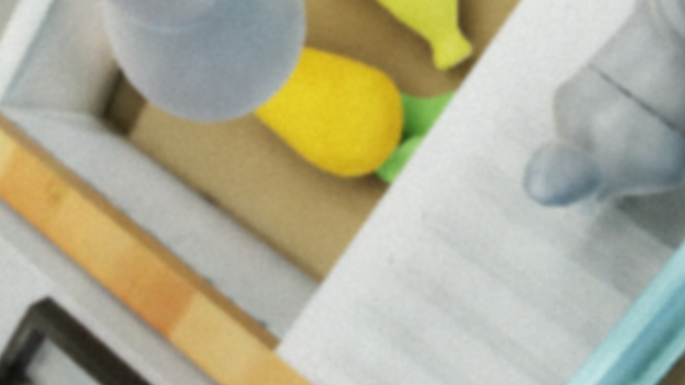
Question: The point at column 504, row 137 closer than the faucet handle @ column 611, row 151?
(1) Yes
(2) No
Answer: 2

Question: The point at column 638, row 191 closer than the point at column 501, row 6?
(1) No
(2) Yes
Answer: 2

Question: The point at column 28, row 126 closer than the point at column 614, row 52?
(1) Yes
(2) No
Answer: 2

